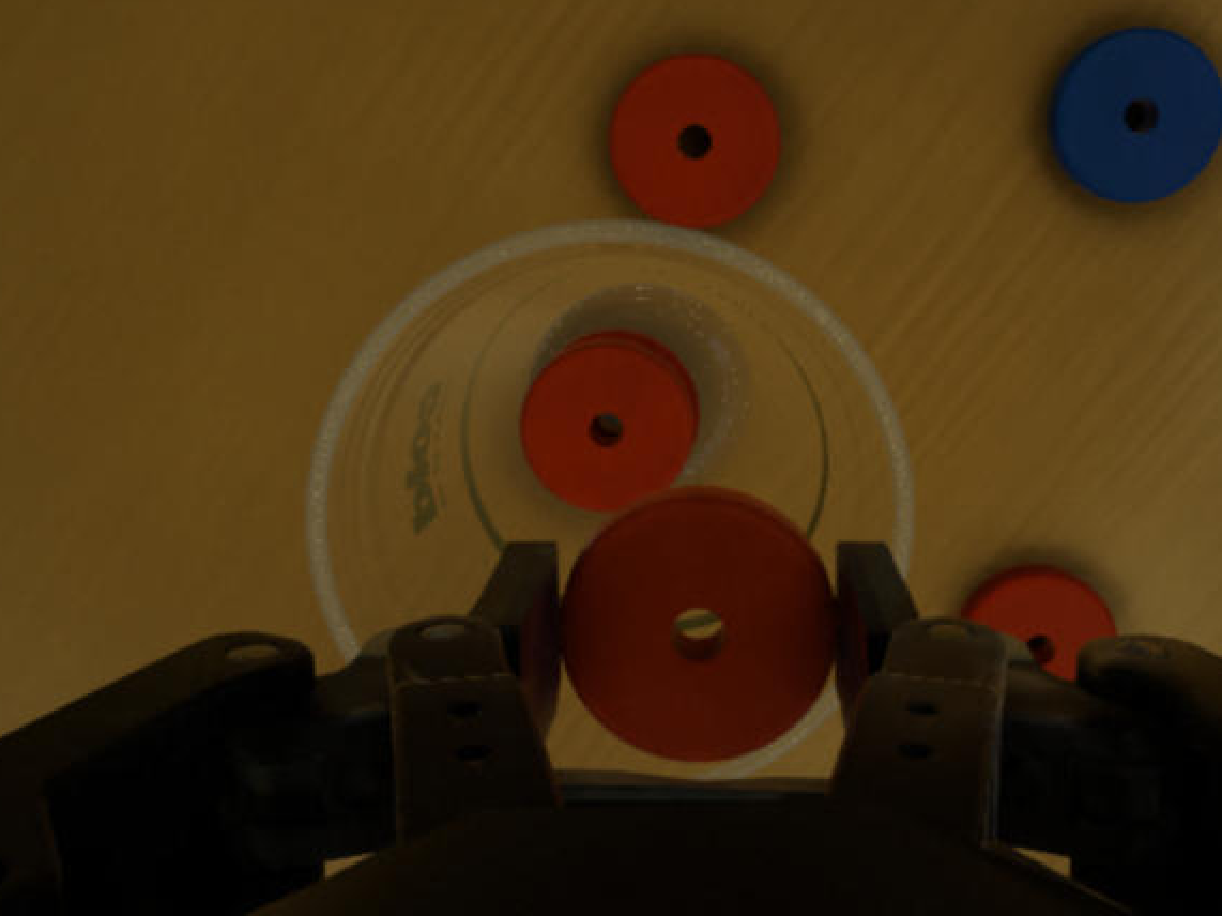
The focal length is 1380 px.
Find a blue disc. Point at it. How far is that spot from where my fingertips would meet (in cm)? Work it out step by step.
Where the fingertips would meet: at (698, 609), depth ≈ 19.3 cm
Blue disc: at (1133, 58), depth ≈ 29.9 cm
Forward = object depth - fingertip depth = 29.9 - 19.3 = 10.6 cm
Right of the fingertips ≈ 9.4 cm
Down from the fingertips ≈ -10.3 cm
Total distance = √(forward² + right² + down²) = √(10.6² + 9.4² + (-10.3)²) = 17.5 cm
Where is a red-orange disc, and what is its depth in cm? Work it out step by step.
Position in the image: (666, 86)
Opposite edges: (608, 141), (780, 141)
Span in the image = 780 - 608 = 172 px
Real span ≈ 3.8 cm
Distance from the camera = focal length × real span / span in the image = 1380 × 3.8 / 172 = 30.5 cm
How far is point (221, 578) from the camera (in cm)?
32.9
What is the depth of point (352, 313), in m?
0.317
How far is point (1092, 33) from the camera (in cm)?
30.6
